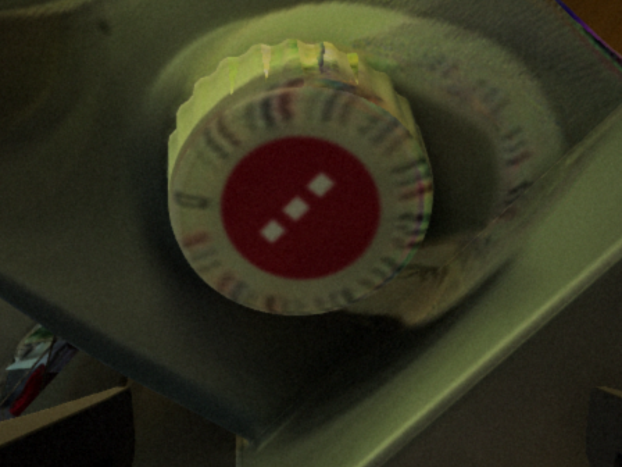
Distance from camera: which is greater, pixel x=318, y=123 or pixel x=293, y=356?
Pixel x=293, y=356

Is the distance from the camera to pixel x=10, y=52 smaller than the distance from the camera to pixel x=454, y=253? True or false?
True

depth of pixel x=253, y=334
19.0 centimetres

